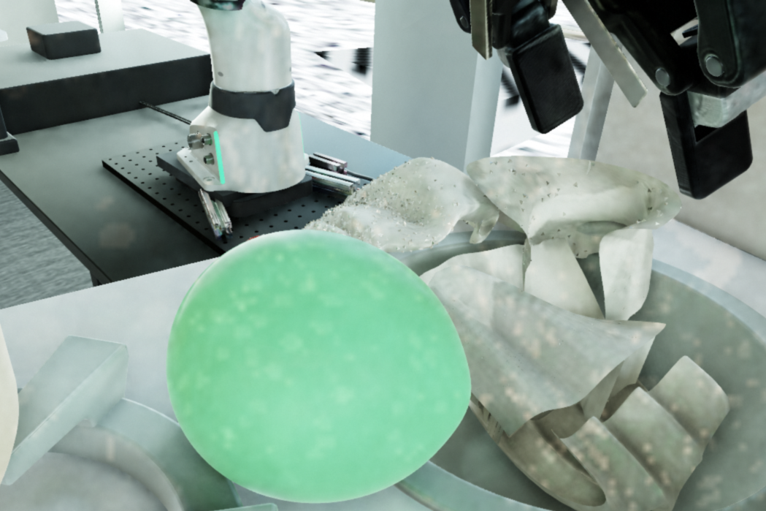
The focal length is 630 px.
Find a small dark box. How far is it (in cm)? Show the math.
Pixel: (82, 40)
Endpoints: (30, 44), (98, 35)
Size in the image = √((98 − 30)² + (44 − 35)²) = 69 px
Actual size ≈ 15.6 cm
Depth = focal length × actual size / size in the image = 630 × 15.6 / 69 = 142.4 cm
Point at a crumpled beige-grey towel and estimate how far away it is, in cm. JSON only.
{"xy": [553, 368], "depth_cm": 21.9}
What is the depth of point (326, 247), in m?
0.14
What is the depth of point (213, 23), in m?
0.81
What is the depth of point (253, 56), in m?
0.83
